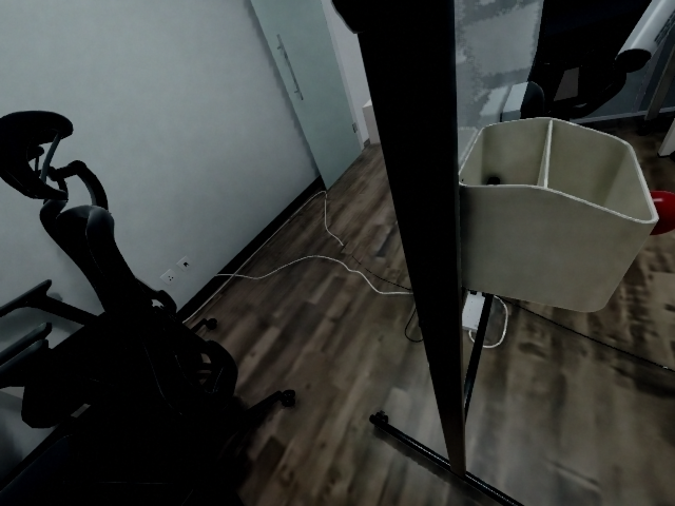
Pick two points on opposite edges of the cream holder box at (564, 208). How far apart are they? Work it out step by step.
Physical size ~ 15.1 cm
Edges: (546, 304), (581, 125)
Size in pixels = sqrt((581 - 546)**2 + (304 - 125)**2) = 182 px
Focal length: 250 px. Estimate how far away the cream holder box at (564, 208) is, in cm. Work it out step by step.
Distance from the camera = focal length * physical size / size in pixels = 250 * 15.1 / 182 = 20.7 cm
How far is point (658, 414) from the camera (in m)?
0.715
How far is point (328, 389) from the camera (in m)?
1.084
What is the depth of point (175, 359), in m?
0.629
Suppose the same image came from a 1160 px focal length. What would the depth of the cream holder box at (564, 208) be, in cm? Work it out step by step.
Distance from the camera = focal length * physical size / size in pixels = 1160 * 15.1 / 182 = 96.2 cm
